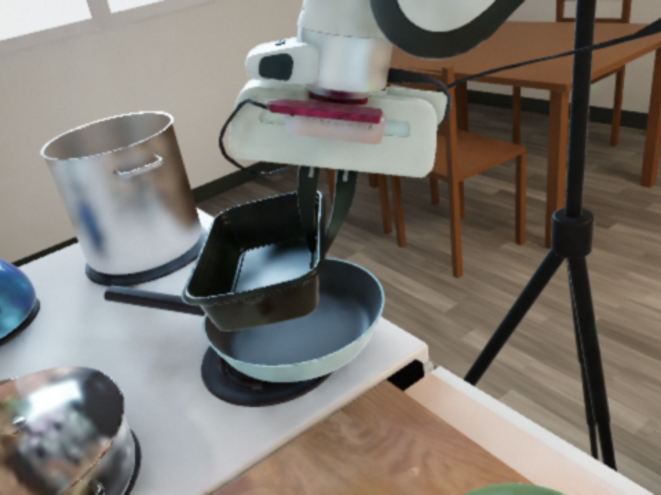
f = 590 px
camera to the steel pot located at <99, 476> distance pls
555 mm

From the camera's point of view, is the black container located at <266, 281> more than 800 mm away?
nope

Assess if the long pale slab located at <543, 435> is at a larger distance from the camera than the stock pot located at <128, 194>.
nope

What's the depth to the surface at <371, 105>?
547 mm

